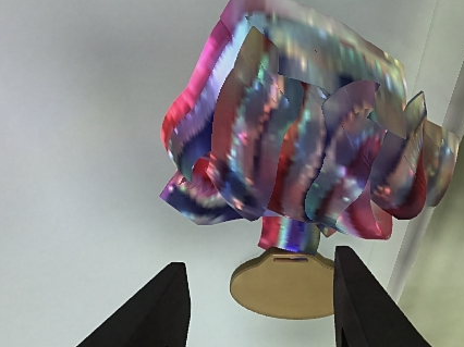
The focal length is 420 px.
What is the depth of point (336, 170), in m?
0.062
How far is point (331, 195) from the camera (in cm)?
6.3
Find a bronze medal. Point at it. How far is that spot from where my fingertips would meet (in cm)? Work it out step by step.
Where the fingertips would meet: pixel (261, 276), depth ≈ 8.9 cm
Bronze medal: pixel (302, 145), depth ≈ 6.2 cm
Forward = object depth - fingertip depth = 6.2 - 8.9 = -2.7 cm
Right of the fingertips ≈ 0.8 cm
Down from the fingertips ≈ -3.0 cm
Distance = sqrt(forward^2 + right^2 + down^2) = sqrt((-2.7)^2 + 0.8^2 + (-3.0)^2) = 4.1 cm
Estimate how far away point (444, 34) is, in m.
0.072
